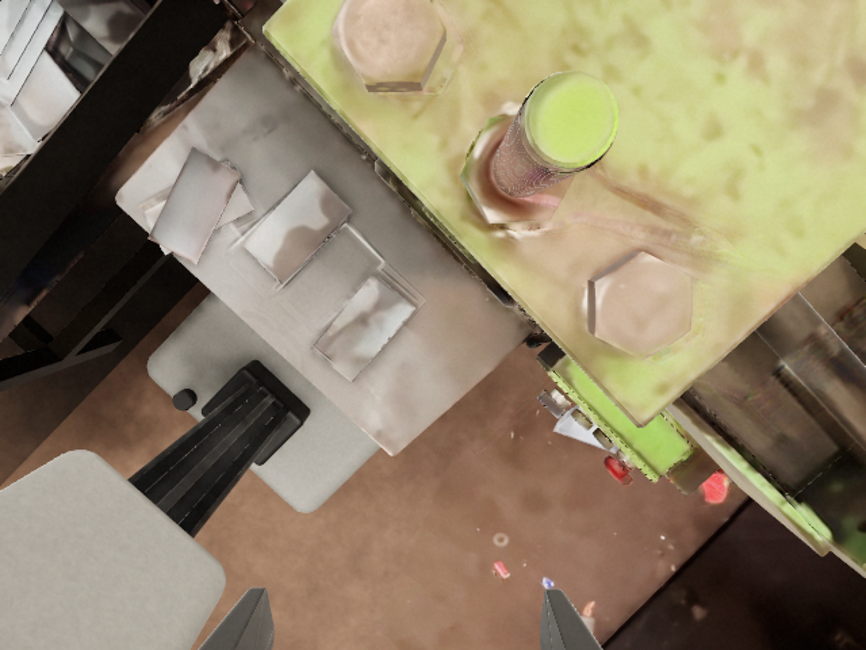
What's the approach distance from the fingertips to the threaded rod, in mm? Format: JSON
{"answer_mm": 51}
How far should the end effector advance along its axis to be level with the spot at [597, 304], in mm? Format: JSON
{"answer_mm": 124}
Please report the left/right offset of the threaded rod from the gripper. Give it in mm. Format: JSON Count right as positive.
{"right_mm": 33}
